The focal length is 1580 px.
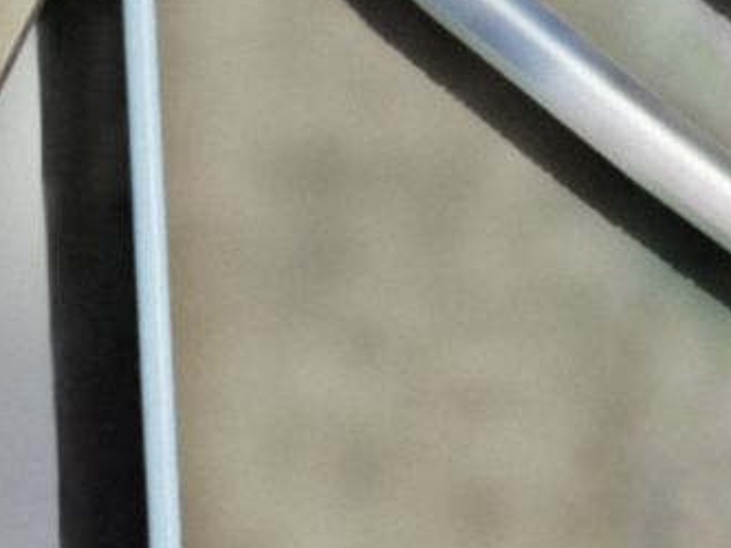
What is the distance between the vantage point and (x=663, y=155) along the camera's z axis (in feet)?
0.359

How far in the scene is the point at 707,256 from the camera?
119 mm

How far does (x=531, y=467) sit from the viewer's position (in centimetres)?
11.7

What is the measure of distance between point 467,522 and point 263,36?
3.9cm

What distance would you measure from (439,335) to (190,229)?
2.0 centimetres

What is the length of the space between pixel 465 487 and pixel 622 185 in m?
0.025

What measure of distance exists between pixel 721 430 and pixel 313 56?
0.041 m

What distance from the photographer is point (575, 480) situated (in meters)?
0.117

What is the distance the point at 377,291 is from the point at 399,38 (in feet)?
0.062

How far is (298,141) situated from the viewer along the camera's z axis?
0.383 feet

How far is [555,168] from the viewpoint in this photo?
118 millimetres

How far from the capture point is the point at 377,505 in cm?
11.6

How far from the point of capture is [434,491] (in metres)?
0.116

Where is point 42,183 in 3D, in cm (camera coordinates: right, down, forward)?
(-2.3, -0.6, 11.1)

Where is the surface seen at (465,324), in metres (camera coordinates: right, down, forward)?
(0.007, 0.004, 0.117)

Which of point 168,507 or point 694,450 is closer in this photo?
point 168,507

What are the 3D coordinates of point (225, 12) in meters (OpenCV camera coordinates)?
(-0.010, -0.019, 0.117)

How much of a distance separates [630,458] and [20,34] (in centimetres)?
5.5

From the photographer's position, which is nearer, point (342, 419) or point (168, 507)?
point (168, 507)

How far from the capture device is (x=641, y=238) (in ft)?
0.388
